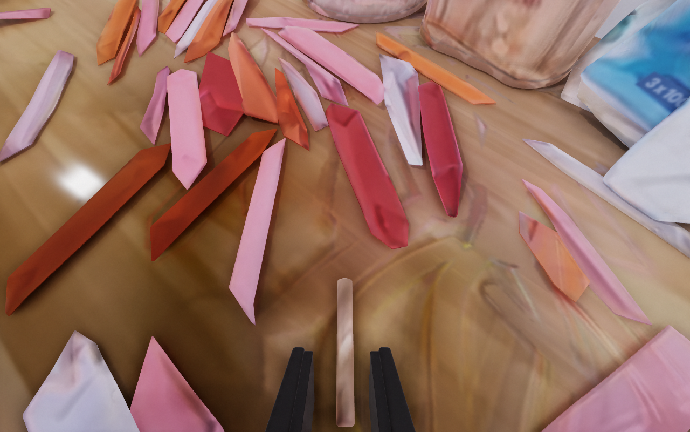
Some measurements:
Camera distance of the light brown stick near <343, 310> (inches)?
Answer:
about 5.2 in
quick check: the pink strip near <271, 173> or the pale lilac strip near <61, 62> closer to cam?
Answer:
the pink strip
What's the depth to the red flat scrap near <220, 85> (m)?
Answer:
about 0.206 m
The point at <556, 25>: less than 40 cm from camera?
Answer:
yes
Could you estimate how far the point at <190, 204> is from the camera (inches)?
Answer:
about 6.3 in
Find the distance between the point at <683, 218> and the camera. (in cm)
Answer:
about 15.1 cm
